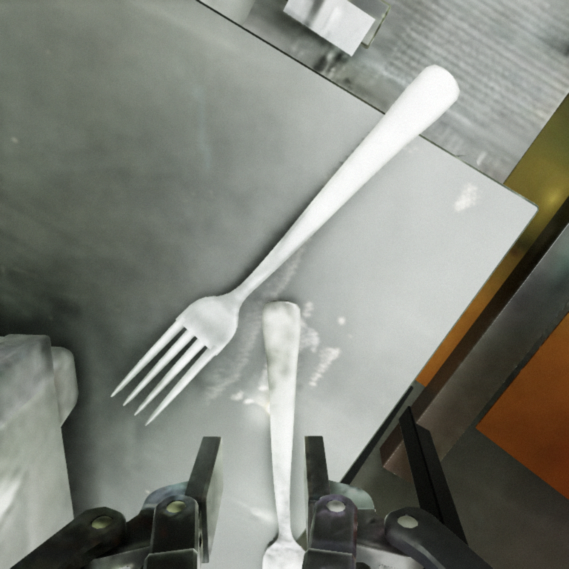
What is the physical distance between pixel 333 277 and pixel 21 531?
155 millimetres

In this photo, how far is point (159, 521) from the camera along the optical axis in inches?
5.20

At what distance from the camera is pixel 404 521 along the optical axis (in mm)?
132

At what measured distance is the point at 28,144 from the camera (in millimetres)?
217

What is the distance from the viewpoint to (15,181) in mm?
222

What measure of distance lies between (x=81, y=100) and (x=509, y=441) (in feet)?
3.564

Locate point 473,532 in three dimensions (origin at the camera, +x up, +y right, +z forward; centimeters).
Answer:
(-55.0, 42.0, 112.7)

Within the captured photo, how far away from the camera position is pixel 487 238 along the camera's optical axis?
0.211m

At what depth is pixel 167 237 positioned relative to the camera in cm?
22.3

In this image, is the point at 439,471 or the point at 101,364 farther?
the point at 439,471

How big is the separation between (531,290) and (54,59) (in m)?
0.881

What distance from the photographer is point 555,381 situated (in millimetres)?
1010

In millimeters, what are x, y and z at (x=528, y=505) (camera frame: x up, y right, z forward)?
(-478, 527, 1097)

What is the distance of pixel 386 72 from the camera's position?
88.4 centimetres

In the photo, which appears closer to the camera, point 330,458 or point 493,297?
point 330,458

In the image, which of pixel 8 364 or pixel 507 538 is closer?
pixel 8 364

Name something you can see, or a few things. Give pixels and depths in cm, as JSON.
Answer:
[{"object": "utensil", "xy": [281, 404], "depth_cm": 23.5}, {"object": "silver fork", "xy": [438, 88], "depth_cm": 19.4}]

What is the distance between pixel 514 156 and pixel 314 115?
821 millimetres
